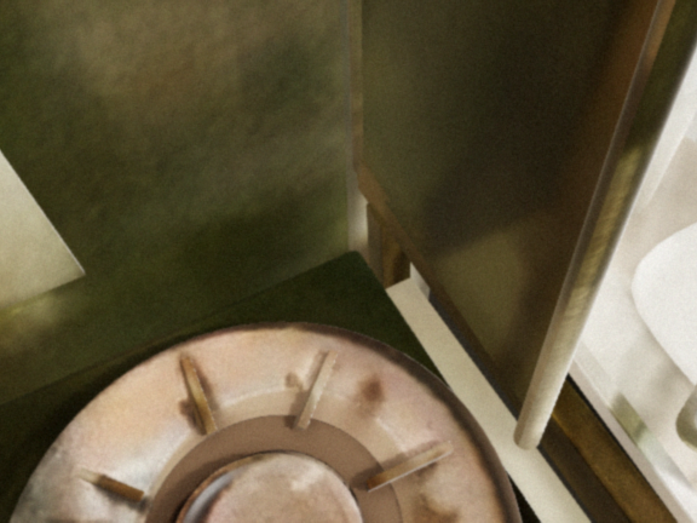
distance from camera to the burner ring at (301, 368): 19.2 inches
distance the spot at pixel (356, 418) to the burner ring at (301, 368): 1.8 inches
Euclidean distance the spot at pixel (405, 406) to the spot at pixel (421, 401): 0.4 inches
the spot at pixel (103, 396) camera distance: 18.5 inches
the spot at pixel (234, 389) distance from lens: 18.9 inches
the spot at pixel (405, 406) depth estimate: 18.6 inches
